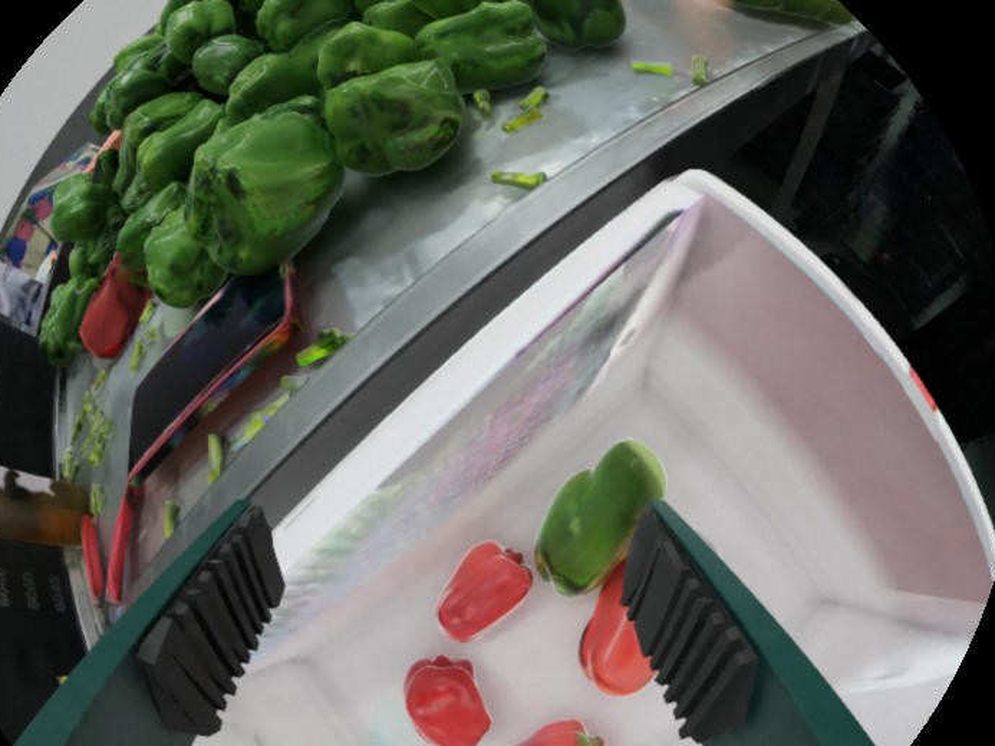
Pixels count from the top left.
> Compute the distance along the gripper's forward axis from the finger tips to the red bell pepper @ (434, 680). (in m) Tell me briefly.
0.122 m forward.
> Should the gripper go up or down in the onboard camera view so it's aimed squarely at the black phone @ (259, 323)? Tell me briefly.
Camera frame says up.
> I'm aiming for the red bell pepper @ (434, 680): left or right from here? Tell me briefly.
That's left.
